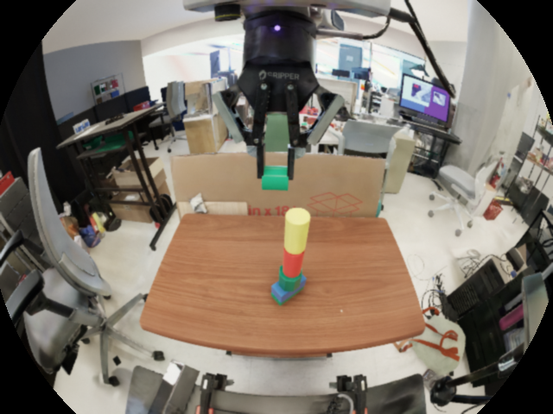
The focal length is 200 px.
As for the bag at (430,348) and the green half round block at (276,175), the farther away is the bag.
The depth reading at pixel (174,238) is 46.8 cm.
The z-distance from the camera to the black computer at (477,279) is 69.6 cm.
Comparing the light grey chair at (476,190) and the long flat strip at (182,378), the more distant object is the light grey chair.
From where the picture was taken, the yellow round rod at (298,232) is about 23.4 cm away.
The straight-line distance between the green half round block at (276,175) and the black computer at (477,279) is 138.3 cm.
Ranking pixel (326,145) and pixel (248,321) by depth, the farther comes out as pixel (326,145).
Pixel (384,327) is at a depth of 29.4 cm.
